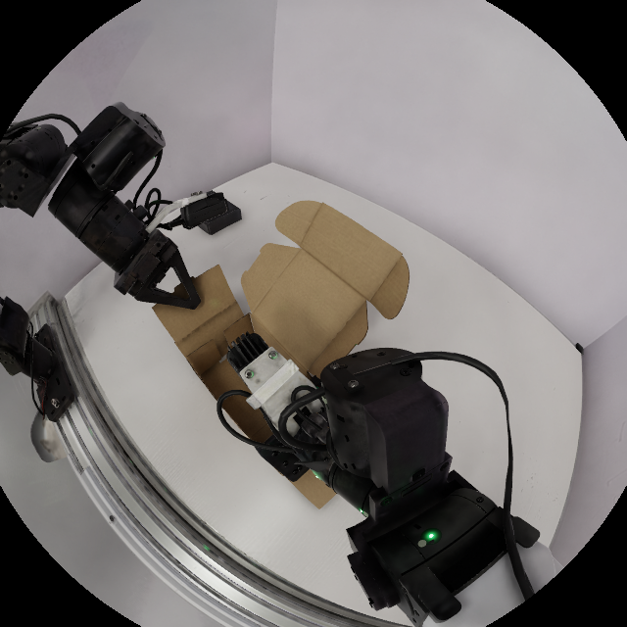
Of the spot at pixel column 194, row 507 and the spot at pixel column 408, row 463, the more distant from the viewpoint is the spot at pixel column 194, row 507.
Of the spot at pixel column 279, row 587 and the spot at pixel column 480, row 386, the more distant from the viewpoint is the spot at pixel column 480, row 386.
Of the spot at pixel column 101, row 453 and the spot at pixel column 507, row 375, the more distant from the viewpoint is the spot at pixel column 507, row 375.
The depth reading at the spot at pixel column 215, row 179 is 576 mm.
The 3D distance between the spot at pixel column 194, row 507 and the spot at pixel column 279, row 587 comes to 155 mm.
